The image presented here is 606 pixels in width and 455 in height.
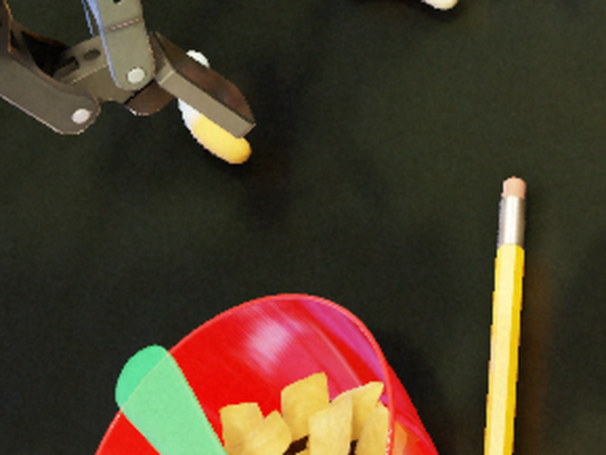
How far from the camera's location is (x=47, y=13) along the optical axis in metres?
1.753

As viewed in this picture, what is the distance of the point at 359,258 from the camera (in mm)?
1592

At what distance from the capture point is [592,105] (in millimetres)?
1553

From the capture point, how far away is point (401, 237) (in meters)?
1.583

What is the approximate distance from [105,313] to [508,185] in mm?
171

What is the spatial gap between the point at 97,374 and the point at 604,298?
0.680 ft

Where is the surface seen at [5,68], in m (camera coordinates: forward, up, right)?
(1.431, 0.044, -0.082)

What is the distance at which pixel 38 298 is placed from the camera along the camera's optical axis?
1687mm

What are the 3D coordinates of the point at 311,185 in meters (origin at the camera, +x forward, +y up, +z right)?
(1.622, 0.013, 0.003)

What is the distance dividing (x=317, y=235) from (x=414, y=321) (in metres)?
0.061

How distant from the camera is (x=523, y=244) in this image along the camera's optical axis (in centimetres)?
154.1

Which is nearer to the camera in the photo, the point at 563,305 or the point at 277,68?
the point at 563,305

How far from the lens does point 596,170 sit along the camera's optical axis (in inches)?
60.61

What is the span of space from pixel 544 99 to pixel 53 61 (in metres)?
0.180

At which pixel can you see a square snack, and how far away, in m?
(328,449), 1.524 m

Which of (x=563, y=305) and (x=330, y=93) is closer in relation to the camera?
(x=563, y=305)

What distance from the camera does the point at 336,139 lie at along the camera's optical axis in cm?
162.4
